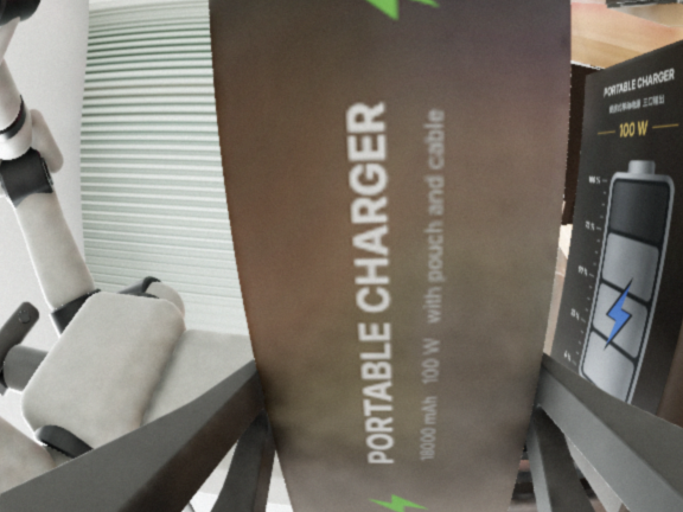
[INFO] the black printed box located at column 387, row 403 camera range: 9.7 cm.
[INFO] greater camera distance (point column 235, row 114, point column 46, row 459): Point column 46, row 459.
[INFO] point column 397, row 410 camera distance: 9.8 cm.
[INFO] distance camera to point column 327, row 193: 8.0 cm.
